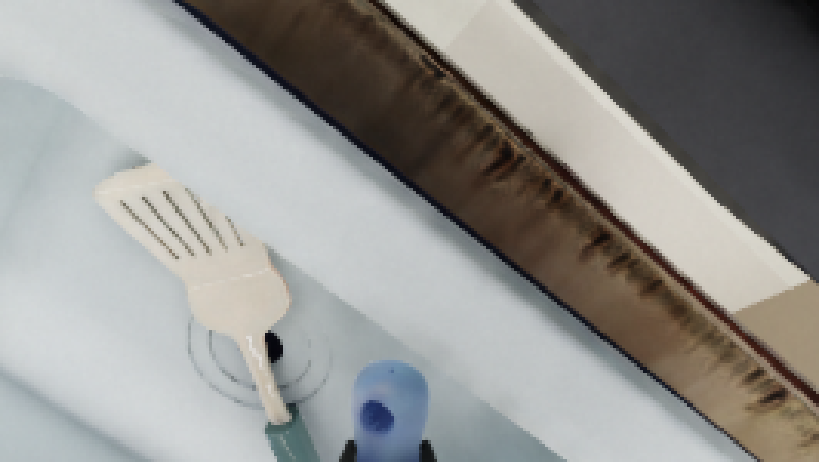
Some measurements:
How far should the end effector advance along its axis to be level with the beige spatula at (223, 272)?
0.046 meters
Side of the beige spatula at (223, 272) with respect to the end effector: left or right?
Left
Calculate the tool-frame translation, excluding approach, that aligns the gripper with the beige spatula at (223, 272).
0.060 meters left; 0.037 meters up
